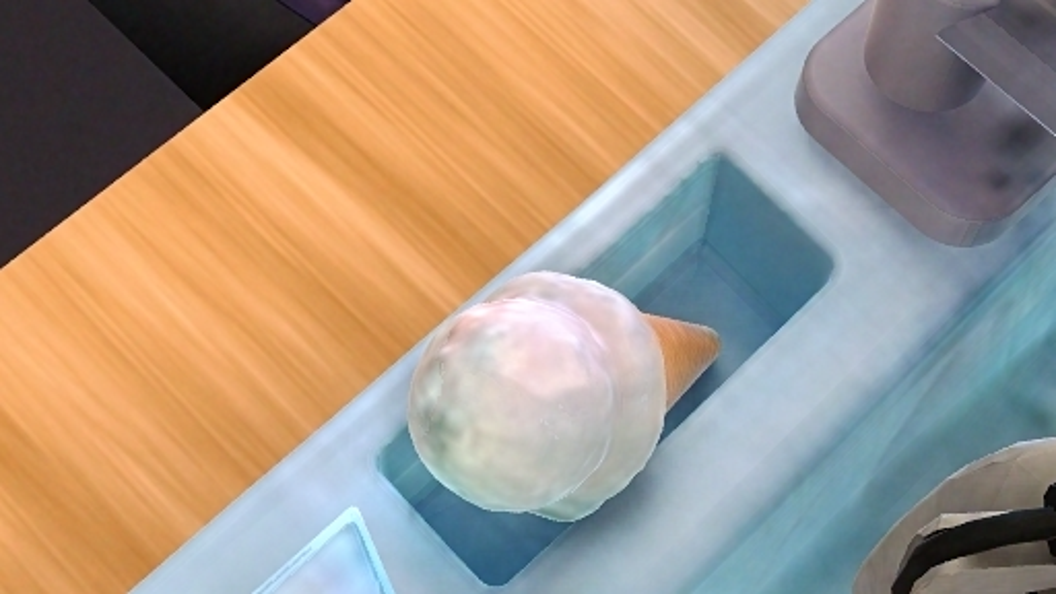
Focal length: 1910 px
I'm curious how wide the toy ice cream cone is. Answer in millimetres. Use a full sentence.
A grasp on the toy ice cream cone requires a jaw opening of about 43 millimetres.

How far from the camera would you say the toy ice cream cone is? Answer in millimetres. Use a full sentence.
From the viewpoint of this photo, the toy ice cream cone is 313 millimetres away.

